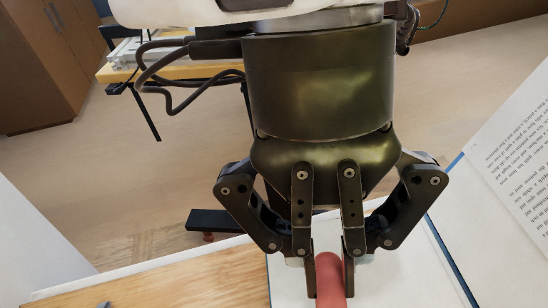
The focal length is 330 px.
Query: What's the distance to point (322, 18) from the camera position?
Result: 13.3 centimetres
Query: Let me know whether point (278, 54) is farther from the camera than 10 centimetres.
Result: Yes
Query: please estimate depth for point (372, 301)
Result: 26.1 centimetres
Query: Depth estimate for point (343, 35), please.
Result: 13.0 centimetres
